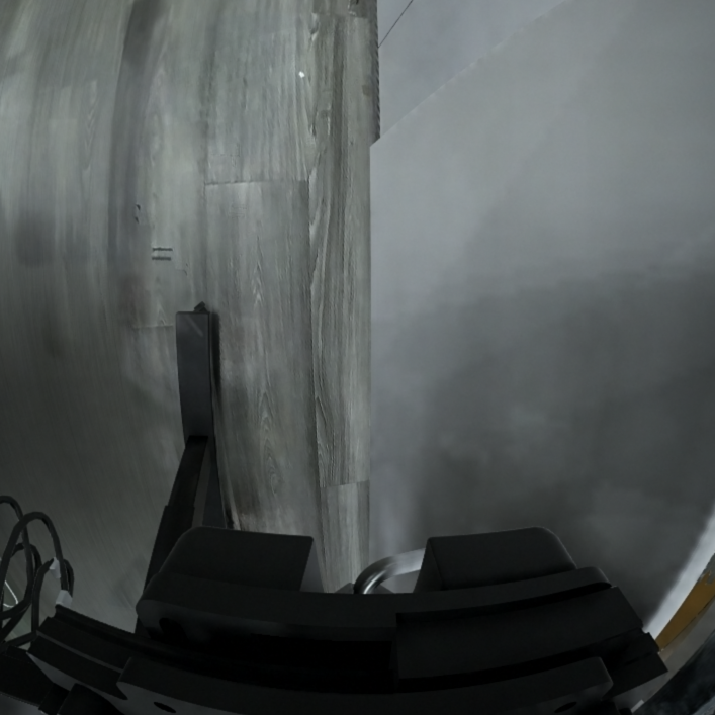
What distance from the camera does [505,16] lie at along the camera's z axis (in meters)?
0.255

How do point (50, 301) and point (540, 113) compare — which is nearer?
point (540, 113)

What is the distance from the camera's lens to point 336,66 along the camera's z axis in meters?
0.684

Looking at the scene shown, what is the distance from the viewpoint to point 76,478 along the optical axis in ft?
2.533

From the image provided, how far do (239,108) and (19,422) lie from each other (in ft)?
3.118

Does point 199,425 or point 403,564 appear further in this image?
point 199,425

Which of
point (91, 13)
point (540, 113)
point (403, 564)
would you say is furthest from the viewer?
point (91, 13)

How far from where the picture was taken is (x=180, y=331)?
0.684m

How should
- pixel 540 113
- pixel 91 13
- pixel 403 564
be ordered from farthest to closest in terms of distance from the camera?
pixel 91 13
pixel 403 564
pixel 540 113

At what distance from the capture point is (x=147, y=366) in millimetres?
761

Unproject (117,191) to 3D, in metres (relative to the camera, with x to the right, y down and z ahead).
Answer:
(-0.520, -0.355, 0.643)

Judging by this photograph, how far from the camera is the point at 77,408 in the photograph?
2.408 feet

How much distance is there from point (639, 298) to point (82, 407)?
1000 mm

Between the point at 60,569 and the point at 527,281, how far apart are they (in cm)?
35.8

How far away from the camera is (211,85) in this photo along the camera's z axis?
24.80 inches

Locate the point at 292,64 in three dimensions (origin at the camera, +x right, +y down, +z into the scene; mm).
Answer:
(-147, -662, 660)

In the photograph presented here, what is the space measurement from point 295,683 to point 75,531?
1225 millimetres

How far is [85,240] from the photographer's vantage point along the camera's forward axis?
25.54 inches

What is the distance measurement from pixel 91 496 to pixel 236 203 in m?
0.847

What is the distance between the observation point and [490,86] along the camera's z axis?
2.60 inches

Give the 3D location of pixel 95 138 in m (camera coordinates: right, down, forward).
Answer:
(-0.584, -0.482, 0.589)

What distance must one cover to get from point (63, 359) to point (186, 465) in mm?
430

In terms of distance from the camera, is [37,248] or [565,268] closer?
[565,268]
